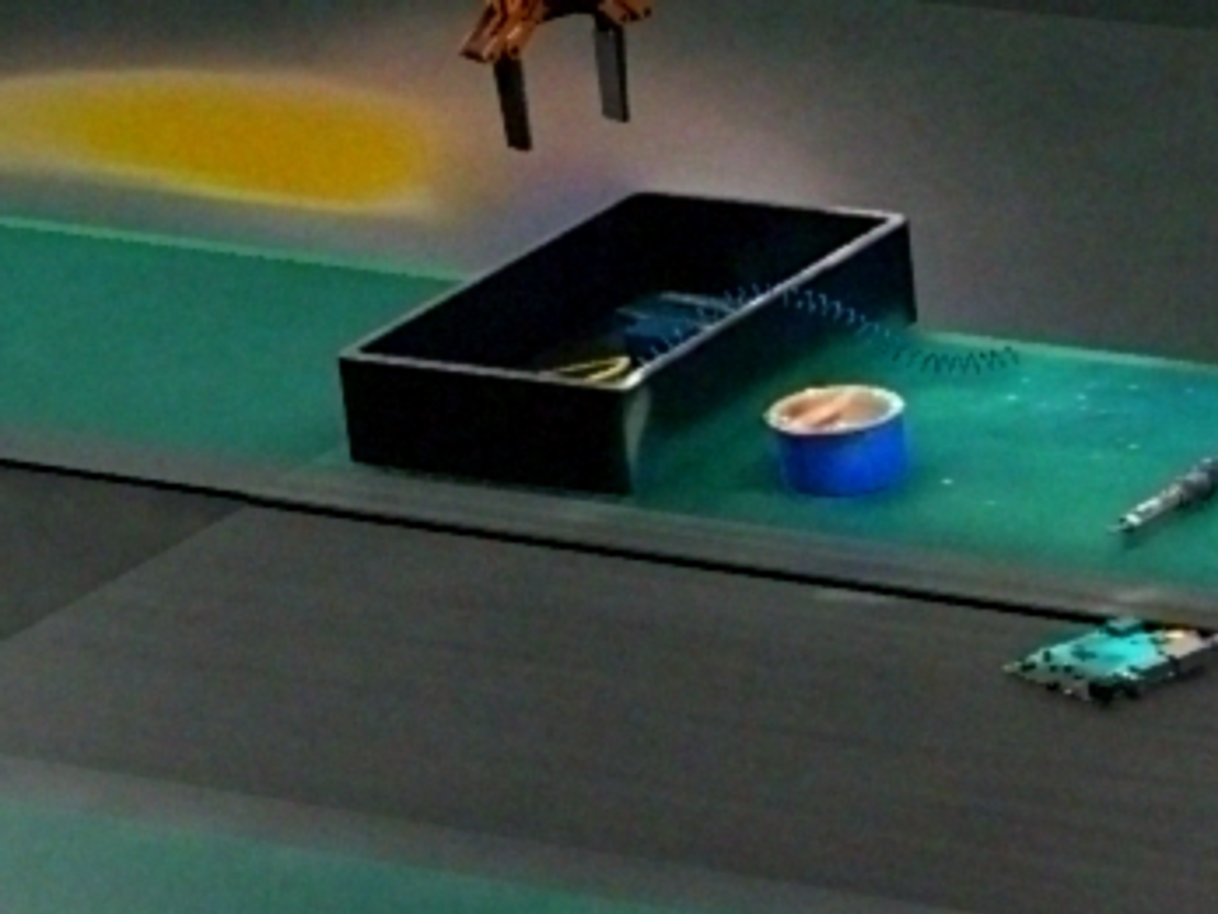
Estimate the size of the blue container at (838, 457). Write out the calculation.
Actual size ~ 8.1 cm
Edges: (777, 448), (902, 435)
Size in the image = sqrt((902 - 777)**2 + (448 - 435)**2) = 126 px
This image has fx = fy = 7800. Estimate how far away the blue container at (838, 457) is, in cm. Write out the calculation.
Depth = focal length * actual size / size in the image = 7800 * 8.1 / 126 = 501.4 cm
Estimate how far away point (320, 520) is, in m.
5.050
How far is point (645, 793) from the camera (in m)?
4.578
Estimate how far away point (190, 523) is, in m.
5.061
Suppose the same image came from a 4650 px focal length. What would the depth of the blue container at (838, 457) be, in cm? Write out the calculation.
Depth = focal length * actual size / size in the image = 4650 * 8.1 / 126 = 298.9 cm
